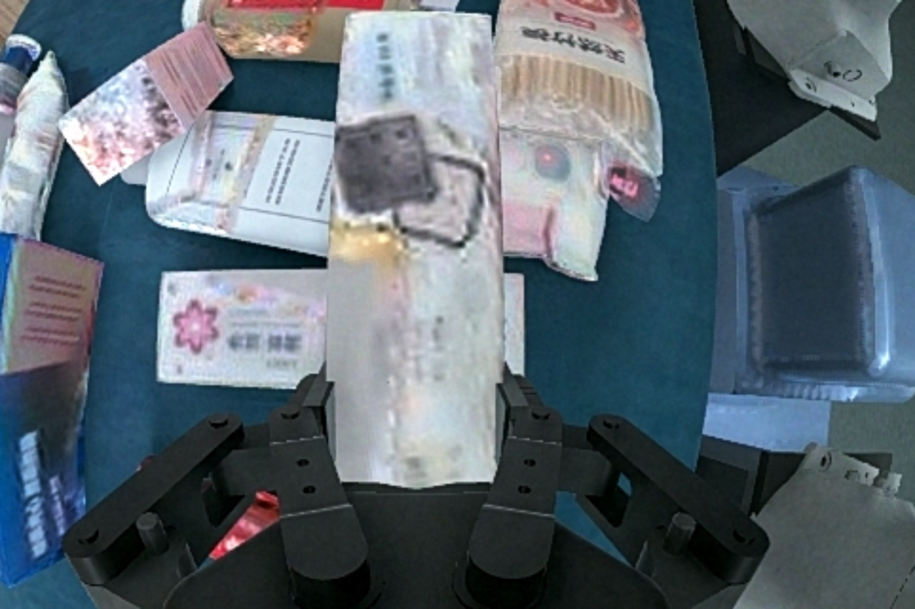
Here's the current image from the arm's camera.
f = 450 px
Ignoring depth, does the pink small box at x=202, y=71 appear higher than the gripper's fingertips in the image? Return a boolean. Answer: True.
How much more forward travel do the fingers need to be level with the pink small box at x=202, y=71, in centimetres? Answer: Approximately 11.9 centimetres.
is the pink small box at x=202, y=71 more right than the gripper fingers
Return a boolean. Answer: false
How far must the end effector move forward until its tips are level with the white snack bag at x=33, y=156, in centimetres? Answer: It's 13.1 centimetres.
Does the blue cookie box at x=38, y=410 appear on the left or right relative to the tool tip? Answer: I'm going with left.
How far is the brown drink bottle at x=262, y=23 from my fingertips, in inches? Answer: The gap is 9.5 inches.
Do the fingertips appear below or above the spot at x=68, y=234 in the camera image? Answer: In the camera image, the fingertips are below the spot at x=68, y=234.
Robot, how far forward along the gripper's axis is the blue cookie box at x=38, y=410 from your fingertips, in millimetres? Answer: 44 millimetres in the pointing direction.
